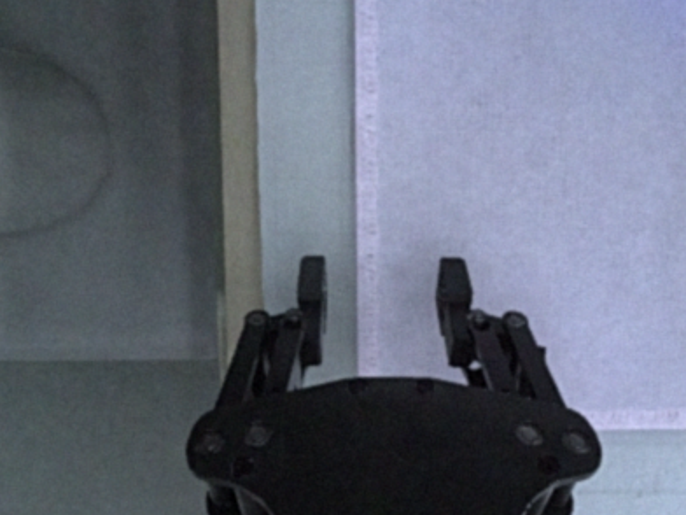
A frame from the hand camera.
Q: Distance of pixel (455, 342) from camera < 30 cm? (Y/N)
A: Y
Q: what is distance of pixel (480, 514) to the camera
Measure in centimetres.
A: 9.9
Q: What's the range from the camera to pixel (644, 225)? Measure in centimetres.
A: 18.9
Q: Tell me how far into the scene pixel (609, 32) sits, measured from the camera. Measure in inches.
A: 7.4
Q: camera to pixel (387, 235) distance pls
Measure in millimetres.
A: 191
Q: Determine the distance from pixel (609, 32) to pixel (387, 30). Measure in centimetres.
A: 7.6
